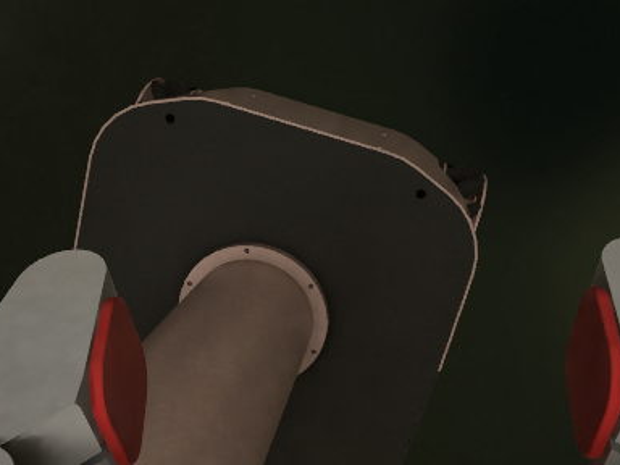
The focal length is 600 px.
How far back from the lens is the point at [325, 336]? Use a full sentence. The point at [325, 336] appears at a camera distance of 748 millimeters.
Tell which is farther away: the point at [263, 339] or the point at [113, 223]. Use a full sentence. Of the point at [263, 339] and the point at [113, 223], the one with the larger depth is the point at [113, 223].
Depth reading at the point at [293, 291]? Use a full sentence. The distance between the lens and the point at [293, 291] is 706 millimeters.
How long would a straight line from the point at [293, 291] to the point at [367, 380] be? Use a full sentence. As the crow flies, the point at [293, 291] to the point at [367, 380] is 166 millimeters.
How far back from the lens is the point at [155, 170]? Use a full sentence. From the viewpoint of this photo, the point at [155, 170] is 737 millimeters away.
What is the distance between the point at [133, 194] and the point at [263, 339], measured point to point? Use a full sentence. Measured point to point, the point at [133, 194] and the point at [263, 339] are 283 millimeters apart.
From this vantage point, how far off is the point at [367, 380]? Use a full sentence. From the look of it, the point at [367, 380] is 769 millimeters from the camera.
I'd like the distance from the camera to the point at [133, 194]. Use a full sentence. The range from the camera to the point at [133, 194] is 751 millimeters.
